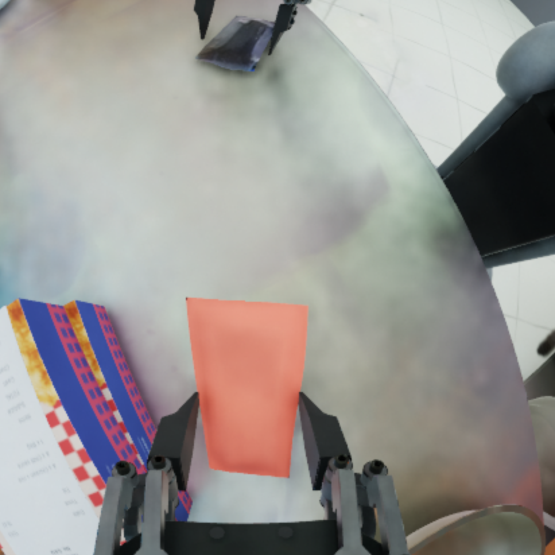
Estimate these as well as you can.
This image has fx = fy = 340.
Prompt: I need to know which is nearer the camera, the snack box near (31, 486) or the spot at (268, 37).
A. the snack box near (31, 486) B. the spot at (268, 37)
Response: A.

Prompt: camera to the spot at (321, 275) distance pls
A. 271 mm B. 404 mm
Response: A.

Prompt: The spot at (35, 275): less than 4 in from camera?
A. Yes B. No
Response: B.

